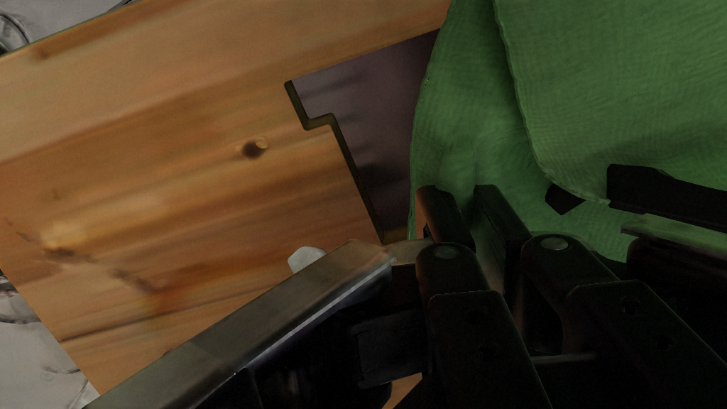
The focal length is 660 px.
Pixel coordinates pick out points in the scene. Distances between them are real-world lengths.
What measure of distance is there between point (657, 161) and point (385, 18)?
11.4 centimetres

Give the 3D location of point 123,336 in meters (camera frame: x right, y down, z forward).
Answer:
(-0.122, 0.067, 0.336)

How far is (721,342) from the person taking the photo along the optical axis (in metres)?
0.121

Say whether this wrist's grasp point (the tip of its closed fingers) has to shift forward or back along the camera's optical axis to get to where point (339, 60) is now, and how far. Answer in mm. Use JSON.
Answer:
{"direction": "forward", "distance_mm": 80}

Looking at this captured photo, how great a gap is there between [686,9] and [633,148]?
0.126ft

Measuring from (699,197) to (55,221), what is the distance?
0.863ft

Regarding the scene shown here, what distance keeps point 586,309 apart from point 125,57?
0.216m

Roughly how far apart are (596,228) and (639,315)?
11.4 cm

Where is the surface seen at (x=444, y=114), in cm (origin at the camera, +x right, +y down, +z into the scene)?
(2.0, -2.2, 16.3)

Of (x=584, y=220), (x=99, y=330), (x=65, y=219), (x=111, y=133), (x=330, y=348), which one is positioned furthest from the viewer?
(x=99, y=330)

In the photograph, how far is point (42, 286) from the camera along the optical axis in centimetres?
32.2

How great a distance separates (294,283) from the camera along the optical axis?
0.111m

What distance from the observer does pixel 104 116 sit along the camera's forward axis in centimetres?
27.2

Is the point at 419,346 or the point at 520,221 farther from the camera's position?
the point at 520,221

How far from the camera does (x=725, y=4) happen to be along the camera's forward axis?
0.147 metres

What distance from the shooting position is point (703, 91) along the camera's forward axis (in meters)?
0.164

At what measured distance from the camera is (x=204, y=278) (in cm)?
31.3

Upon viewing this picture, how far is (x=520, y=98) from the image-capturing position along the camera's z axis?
0.157 meters

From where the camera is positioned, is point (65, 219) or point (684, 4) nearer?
point (684, 4)

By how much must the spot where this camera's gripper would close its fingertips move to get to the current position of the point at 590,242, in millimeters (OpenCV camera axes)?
(47, 7, 34)

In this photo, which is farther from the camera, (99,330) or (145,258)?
(99,330)

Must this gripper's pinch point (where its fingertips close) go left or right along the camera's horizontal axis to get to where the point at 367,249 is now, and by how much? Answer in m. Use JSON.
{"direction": "left", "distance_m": 0.024}

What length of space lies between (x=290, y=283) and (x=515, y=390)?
0.044 meters

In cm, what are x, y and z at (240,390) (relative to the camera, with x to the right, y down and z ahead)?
(-1.6, 2.5, 8.8)

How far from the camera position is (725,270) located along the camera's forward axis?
0.363ft

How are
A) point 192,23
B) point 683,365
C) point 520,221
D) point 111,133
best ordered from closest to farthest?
point 683,365, point 520,221, point 192,23, point 111,133

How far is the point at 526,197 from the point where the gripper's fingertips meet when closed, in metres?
0.028
